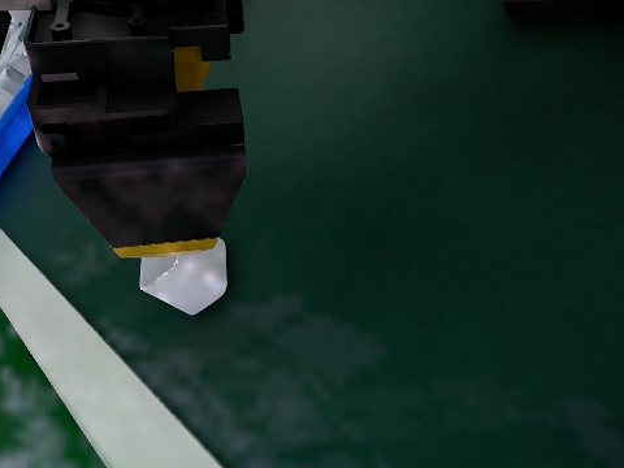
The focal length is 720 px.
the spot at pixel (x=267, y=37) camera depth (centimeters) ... 46.4
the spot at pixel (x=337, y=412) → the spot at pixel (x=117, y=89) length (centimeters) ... 13.8
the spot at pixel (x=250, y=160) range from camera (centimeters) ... 40.1
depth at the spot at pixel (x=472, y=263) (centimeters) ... 25.7
